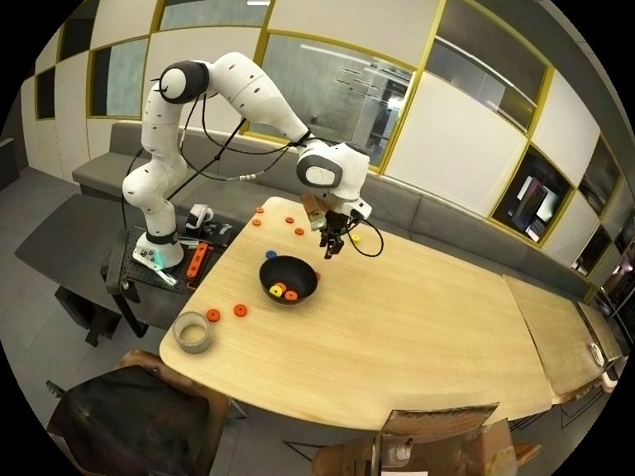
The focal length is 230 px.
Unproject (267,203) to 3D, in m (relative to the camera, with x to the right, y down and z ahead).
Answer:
(-0.235, -0.161, 1.055)

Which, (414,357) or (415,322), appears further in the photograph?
(415,322)

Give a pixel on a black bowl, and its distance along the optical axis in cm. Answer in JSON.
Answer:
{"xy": [298, 278], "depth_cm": 72.1}

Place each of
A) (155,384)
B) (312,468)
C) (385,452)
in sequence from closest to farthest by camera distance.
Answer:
(385,452) → (312,468) → (155,384)

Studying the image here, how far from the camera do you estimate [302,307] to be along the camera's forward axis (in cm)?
65.1

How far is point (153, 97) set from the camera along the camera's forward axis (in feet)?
1.28

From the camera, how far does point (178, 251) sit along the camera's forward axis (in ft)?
2.46

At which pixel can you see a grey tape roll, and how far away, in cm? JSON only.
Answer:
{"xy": [187, 348], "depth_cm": 41.9}

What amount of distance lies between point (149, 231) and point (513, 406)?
4.741ft

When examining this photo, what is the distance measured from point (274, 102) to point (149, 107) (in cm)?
33.2

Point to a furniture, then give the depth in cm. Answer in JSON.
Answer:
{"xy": [325, 464], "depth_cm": 46.2}

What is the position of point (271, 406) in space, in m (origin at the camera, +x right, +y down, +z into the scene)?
(-0.100, 0.369, 0.400)

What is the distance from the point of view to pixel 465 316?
0.77m

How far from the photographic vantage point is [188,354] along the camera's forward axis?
434 mm

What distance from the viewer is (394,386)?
0.50 metres

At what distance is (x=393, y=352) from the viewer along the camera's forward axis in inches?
23.21

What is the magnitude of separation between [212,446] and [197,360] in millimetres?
323

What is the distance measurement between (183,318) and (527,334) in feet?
4.86

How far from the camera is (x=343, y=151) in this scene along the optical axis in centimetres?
51.3

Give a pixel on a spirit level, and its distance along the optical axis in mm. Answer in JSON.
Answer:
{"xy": [200, 250], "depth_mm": 860}

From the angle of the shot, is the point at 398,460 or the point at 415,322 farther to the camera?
the point at 415,322
